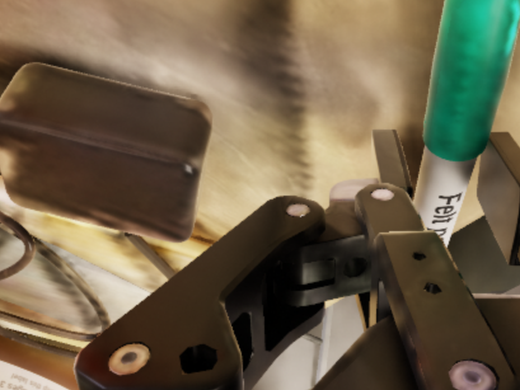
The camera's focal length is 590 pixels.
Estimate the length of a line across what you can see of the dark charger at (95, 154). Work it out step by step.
Real size ~ 4.6 cm
Edge pixels: (80, 221), (113, 80)
Size in pixels = sqrt((113 - 80)**2 + (221 - 80)**2) = 145 px
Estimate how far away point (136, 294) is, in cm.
24.9
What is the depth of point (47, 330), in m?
0.274
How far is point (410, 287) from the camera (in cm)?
8.9
